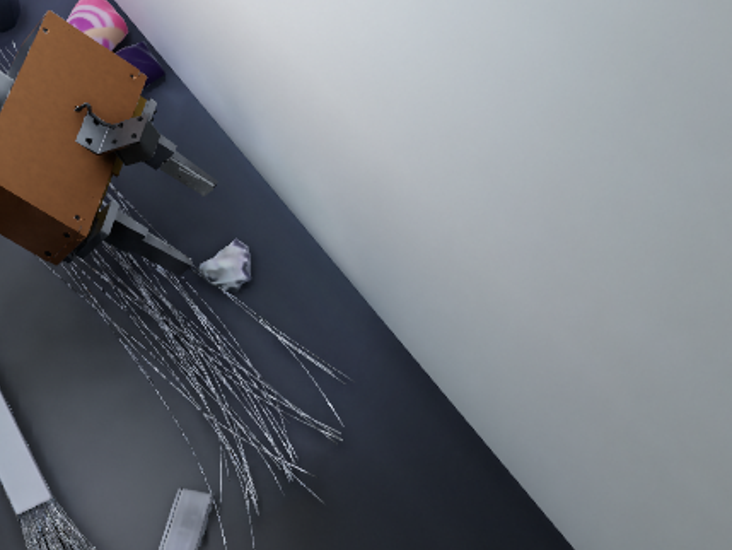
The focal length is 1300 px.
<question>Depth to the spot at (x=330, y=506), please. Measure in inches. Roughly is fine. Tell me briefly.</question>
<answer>Around 32 in.</answer>
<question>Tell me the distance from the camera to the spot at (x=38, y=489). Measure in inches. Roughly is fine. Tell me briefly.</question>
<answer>The spot at (x=38, y=489) sits about 32 in away.</answer>
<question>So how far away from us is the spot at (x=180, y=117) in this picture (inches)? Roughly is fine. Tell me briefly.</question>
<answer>About 41 in from the camera.</answer>
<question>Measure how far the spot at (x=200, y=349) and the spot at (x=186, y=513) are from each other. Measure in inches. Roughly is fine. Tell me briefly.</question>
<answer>Roughly 5 in.</answer>
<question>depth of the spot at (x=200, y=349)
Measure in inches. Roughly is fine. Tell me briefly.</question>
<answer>The spot at (x=200, y=349) sits about 35 in away.</answer>
